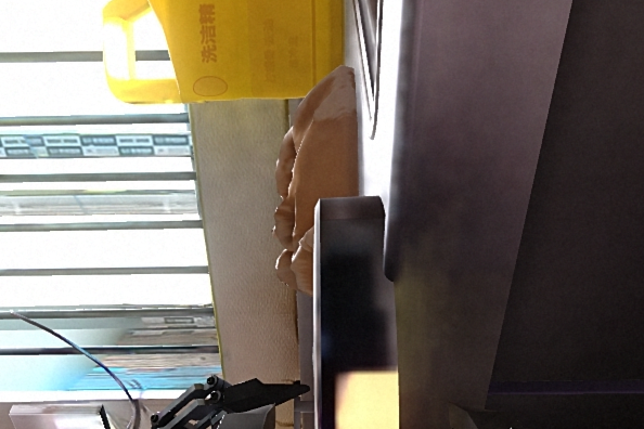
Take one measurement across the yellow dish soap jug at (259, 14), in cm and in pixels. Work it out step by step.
Actual span ≈ 22.5 cm
Opposite edges: (102, 14), (345, 14)
Span in pixels = 345 - 102 = 243 px
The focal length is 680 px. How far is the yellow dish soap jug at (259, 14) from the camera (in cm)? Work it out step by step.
Distance from the camera = focal length * actual span / span in pixels = 680 * 22.5 / 243 = 63.0 cm
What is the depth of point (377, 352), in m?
0.234
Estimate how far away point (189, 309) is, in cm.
111.7
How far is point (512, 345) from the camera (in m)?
0.292
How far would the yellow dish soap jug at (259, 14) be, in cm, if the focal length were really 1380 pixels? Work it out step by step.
Distance from the camera = focal length * actual span / span in pixels = 1380 * 22.5 / 243 = 127.8 cm
